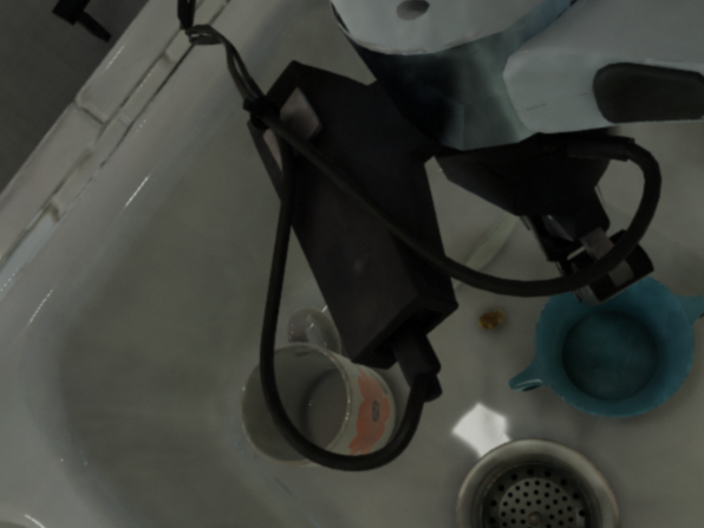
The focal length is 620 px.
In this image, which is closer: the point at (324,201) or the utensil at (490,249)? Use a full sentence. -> Checking the point at (324,201) against the utensil at (490,249), the one with less depth is the point at (324,201).
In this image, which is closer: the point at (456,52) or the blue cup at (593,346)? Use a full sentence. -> Checking the point at (456,52) against the blue cup at (593,346), the one with less depth is the point at (456,52).
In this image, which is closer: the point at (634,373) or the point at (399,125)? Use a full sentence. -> Checking the point at (634,373) against the point at (399,125), the one with less depth is the point at (399,125).
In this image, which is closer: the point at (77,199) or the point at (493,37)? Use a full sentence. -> Checking the point at (77,199) against the point at (493,37), the one with less depth is the point at (493,37).
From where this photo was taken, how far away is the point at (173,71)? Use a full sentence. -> The distance from the camera to the point at (173,71) comes out to 384 mm.
